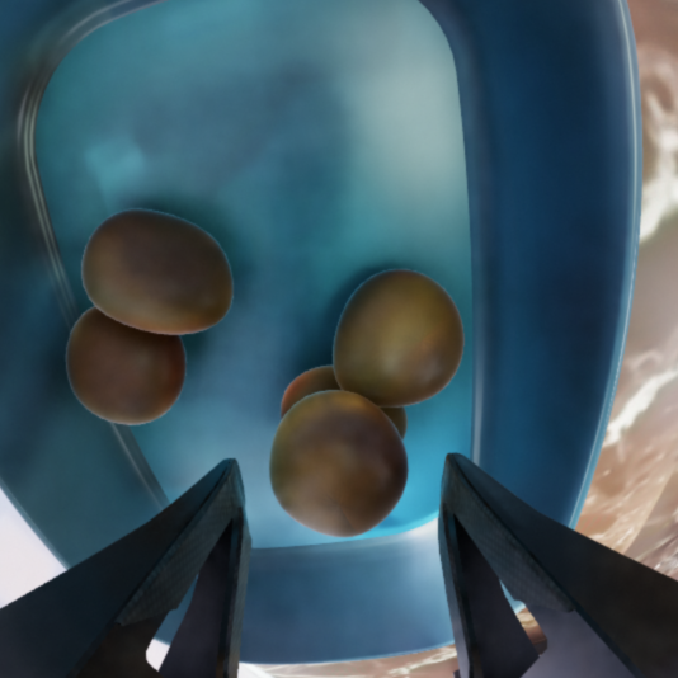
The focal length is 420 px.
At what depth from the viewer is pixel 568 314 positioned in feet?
0.286

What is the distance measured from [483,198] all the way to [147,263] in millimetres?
90

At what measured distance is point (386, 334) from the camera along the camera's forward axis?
10.1 centimetres

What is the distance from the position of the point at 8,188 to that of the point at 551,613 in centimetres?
16.1

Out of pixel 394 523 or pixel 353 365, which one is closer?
pixel 353 365

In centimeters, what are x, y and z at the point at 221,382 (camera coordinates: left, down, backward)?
(3.9, 1.4, -13.5)

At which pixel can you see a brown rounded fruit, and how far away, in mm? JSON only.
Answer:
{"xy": [358, 458], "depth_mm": 91}

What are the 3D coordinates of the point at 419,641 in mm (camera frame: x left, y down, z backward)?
(-31, 121, -136)

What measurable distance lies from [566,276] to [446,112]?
2.14 inches

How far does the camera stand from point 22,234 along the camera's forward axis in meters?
0.102

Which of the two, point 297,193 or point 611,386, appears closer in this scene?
point 611,386

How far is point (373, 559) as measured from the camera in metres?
0.171

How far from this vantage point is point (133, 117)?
9.7cm

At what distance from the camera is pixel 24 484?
9.6 centimetres

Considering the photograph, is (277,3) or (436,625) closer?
(277,3)

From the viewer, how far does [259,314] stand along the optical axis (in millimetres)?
125

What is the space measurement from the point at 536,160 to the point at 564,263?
0.082 ft

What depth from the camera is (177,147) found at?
0.102 meters
